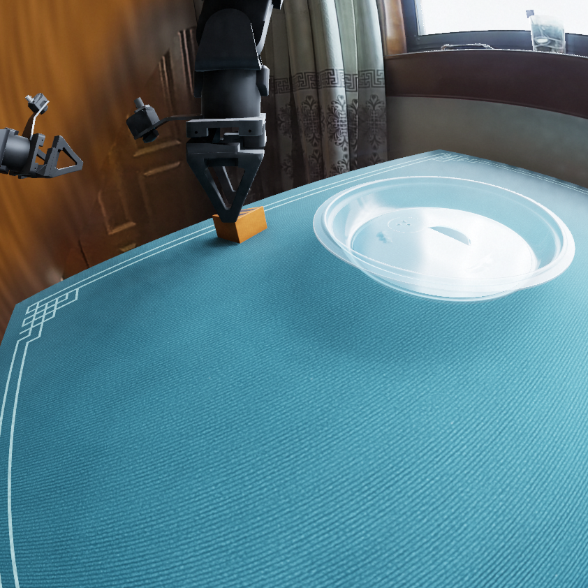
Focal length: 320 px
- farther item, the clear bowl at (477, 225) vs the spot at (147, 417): clear bowl at (477, 225)
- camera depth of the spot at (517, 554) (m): 0.072
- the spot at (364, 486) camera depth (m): 0.117
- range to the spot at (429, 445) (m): 0.126
